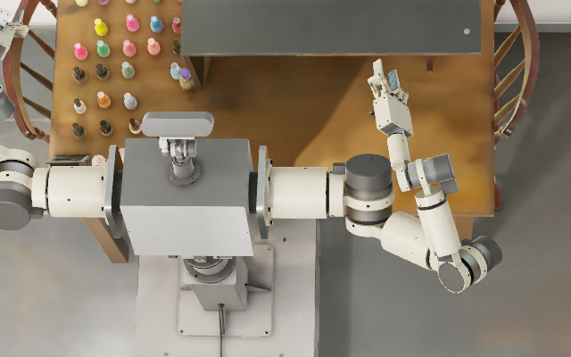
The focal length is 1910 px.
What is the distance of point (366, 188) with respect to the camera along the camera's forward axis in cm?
433.7

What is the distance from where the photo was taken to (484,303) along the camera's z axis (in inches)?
216.90

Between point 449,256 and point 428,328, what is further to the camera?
point 428,328

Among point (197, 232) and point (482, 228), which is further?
point (482, 228)

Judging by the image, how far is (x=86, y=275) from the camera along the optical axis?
5.609m

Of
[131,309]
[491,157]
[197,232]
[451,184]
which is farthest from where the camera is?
[131,309]

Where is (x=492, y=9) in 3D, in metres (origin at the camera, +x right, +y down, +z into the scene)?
(0.537, -0.437, 4.931)

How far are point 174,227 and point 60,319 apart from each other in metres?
1.284

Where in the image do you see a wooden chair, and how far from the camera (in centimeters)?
(20, 115), 486.9 centimeters

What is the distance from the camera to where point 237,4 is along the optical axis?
465.6cm

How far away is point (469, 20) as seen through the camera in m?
4.605

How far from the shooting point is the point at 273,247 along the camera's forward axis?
529.5 cm

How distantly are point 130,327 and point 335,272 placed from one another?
2.025 feet

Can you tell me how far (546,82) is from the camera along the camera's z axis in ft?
18.611

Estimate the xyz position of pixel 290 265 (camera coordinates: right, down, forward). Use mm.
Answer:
(14, 241, 5279)

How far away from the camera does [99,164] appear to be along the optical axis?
4.791 meters

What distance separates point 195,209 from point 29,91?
160.7 cm

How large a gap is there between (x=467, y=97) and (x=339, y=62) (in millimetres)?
343
